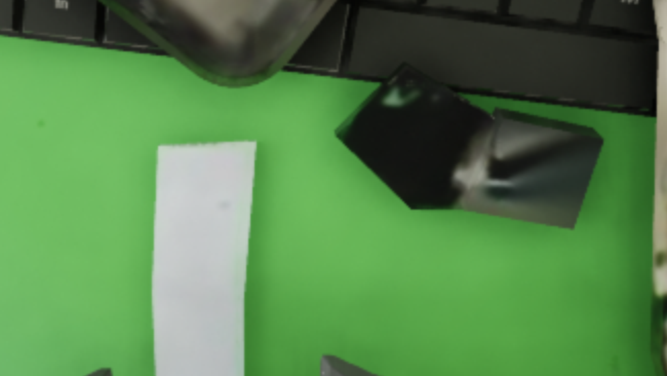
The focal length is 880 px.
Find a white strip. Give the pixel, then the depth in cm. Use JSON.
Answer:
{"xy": [202, 190], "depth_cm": 20.0}

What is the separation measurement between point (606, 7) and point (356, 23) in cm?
5.3

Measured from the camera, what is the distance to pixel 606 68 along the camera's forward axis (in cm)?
20.1

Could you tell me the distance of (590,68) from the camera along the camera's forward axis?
0.200 meters

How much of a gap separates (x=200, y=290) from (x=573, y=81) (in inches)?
3.80

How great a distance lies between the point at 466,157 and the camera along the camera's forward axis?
0.202 meters

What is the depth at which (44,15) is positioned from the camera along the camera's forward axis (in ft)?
0.596

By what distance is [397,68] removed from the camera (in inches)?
7.64

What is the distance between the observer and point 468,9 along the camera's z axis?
194 mm

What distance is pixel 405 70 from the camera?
192 mm

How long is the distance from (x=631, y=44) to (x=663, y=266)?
48mm

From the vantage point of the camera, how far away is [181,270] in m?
0.205

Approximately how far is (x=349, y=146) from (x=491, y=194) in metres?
0.033

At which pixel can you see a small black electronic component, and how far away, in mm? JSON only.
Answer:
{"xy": [448, 146], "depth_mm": 201}

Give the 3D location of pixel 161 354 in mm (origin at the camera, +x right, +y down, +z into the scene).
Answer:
(-42, 41, 212)

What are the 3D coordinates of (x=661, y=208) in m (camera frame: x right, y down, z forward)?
(0.069, 0.005, 0.198)
